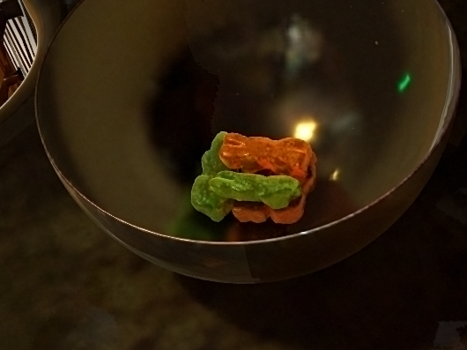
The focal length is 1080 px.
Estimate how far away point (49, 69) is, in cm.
32.1
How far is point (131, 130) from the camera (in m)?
0.35
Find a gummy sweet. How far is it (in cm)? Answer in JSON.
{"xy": [297, 204], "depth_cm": 33.6}
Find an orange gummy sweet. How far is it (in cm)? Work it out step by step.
Location: (238, 147)
Edge pixels: (219, 151), (310, 158)
Span in pixels = sqrt((310 - 219)^2 + (158 - 151)^2) = 91 px
Physical span ≈ 2.9 cm
Distance from the camera = focal length * physical span / span in pixels = 1080 * 2.9 / 91 = 34.4 cm
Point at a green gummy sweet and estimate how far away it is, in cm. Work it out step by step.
Location: (252, 183)
Edge pixels: (210, 186), (301, 193)
Span in pixels = sqrt((301 - 210)^2 + (193 - 186)^2) = 91 px
Physical span ≈ 2.8 cm
Distance from the camera = focal length * physical span / span in pixels = 1080 * 2.8 / 91 = 33.2 cm
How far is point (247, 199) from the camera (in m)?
0.33
